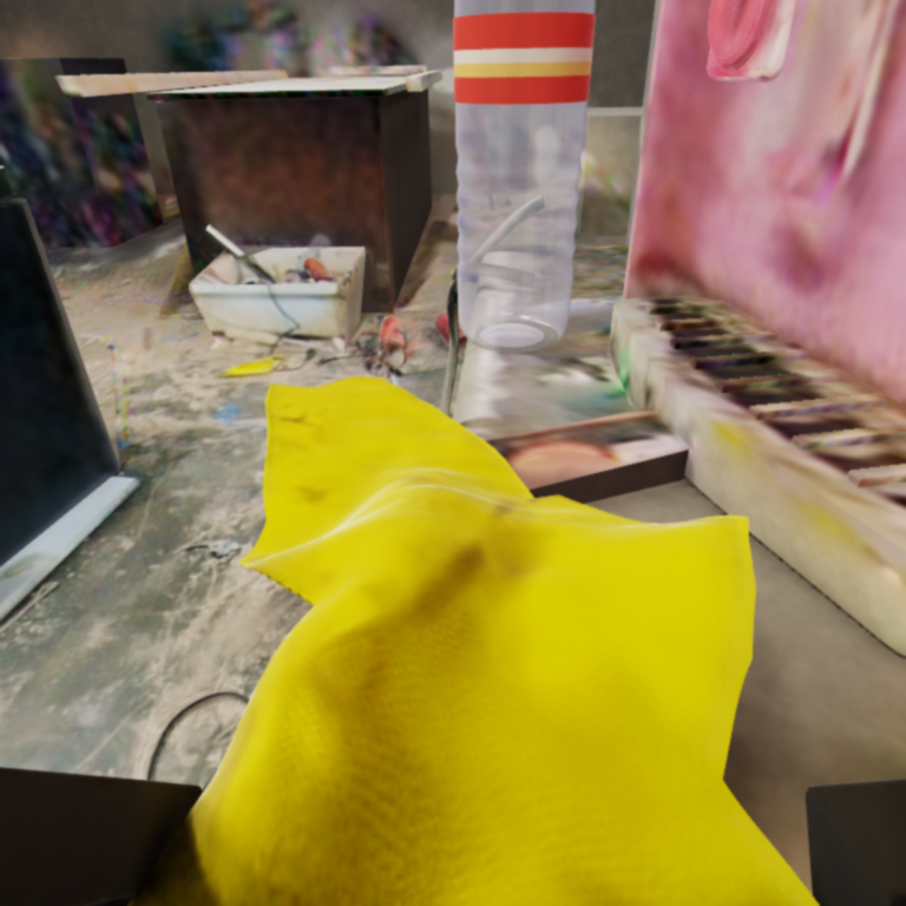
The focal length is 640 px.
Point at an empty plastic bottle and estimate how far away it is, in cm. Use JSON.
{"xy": [549, 59], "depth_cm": 26.2}
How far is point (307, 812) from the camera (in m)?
0.062
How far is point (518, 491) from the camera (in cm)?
14.3
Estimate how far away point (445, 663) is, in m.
0.082
